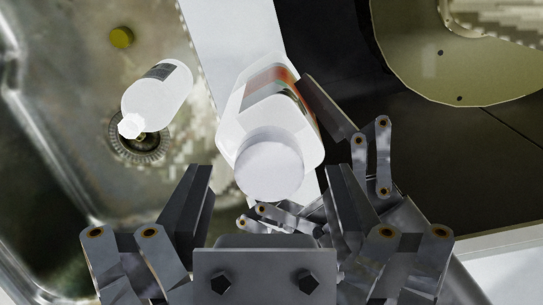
| range to the point at (193,58) from gripper tips | 414 mm. |
| jaw tip to the translucent white bottle at (151,89) distance | 284 mm. |
| wrist-cam fingertip alignment to the point at (473,263) | Right 285 mm, down 266 mm. |
| range to the point at (256,230) from gripper tips | 90 mm. |
